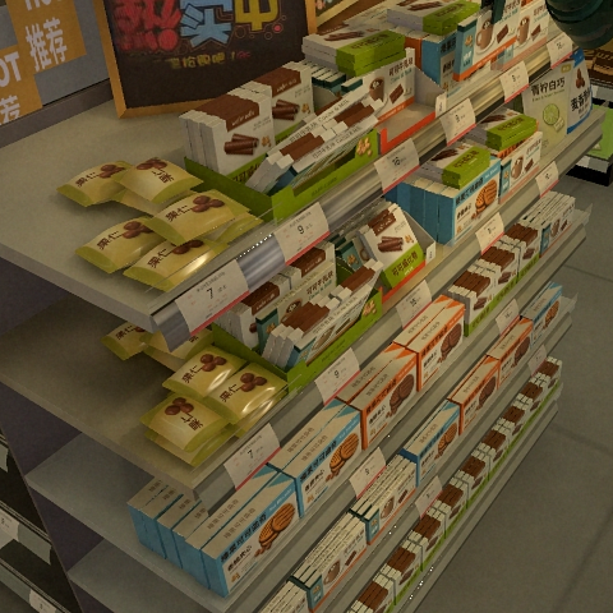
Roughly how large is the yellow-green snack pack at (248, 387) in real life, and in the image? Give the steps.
Real size ≈ 9.0 cm
Edge pixels: (215, 413), (270, 372)
Size in the image = √((270 − 215)² + (413 − 372)²) = 69 px
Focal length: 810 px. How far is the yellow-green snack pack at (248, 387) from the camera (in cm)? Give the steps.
Distance = focal length × real size ÷ size in the image = 810 × 9.0 ÷ 69 = 105.7 cm
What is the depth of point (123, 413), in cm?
107.4
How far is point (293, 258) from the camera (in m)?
0.949
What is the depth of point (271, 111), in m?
0.988
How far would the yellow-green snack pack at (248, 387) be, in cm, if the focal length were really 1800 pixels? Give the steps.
Distance = focal length × real size ÷ size in the image = 1800 × 9.0 ÷ 69 = 234.8 cm
